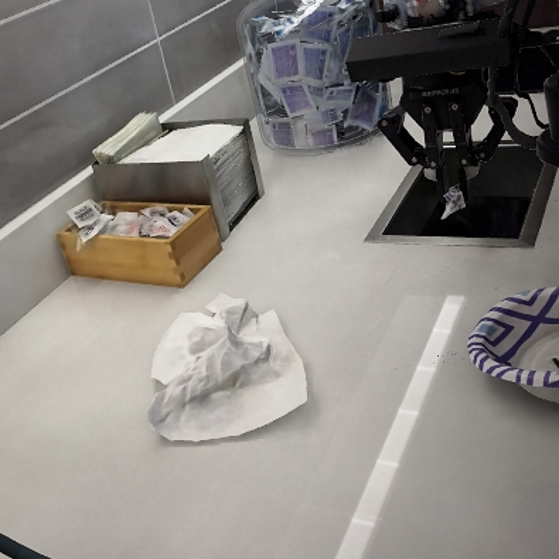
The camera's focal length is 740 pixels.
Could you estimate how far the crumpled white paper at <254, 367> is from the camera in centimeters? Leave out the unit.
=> 67.0
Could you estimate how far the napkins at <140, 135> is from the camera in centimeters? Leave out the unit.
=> 98.7
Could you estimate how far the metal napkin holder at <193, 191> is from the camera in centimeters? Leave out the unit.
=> 90.2
